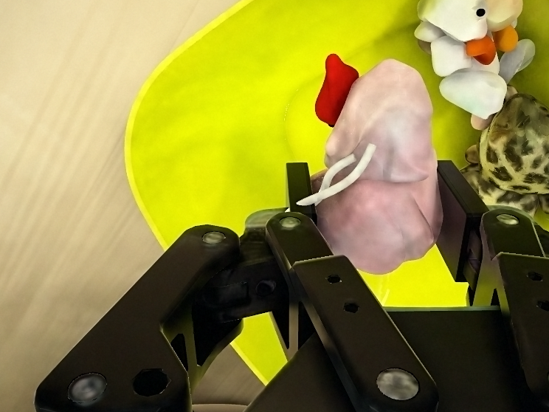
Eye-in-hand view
Does the white plush bird at (x=446, y=24) lie beyond 9cm of the camera? True or false?

true

Which is closer to where the photo was taken from, the pink plush toy at (x=356, y=198) or the spot at pixel (x=288, y=55)?

The pink plush toy at (x=356, y=198).

In this picture, how far from the camera is the spot at pixel (x=246, y=297)?

Somewhere near 12.9cm.

Next: the spot at pixel (x=499, y=405) or the spot at pixel (x=466, y=228), which is closer to the camera?

Pretty sure it's the spot at pixel (x=499, y=405).

Tell me how far into the scene the spot at pixel (x=412, y=176) sits, measured from the camera.

Close to 13.8cm.

Going by depth from the camera, is the spot at pixel (x=374, y=173) the nearer one relative to the spot at pixel (x=53, y=44)? True or false?

true

What distance separates the pink plush toy at (x=356, y=198) from the white plush bird at (x=446, y=24)?

Roughly 8.9cm.

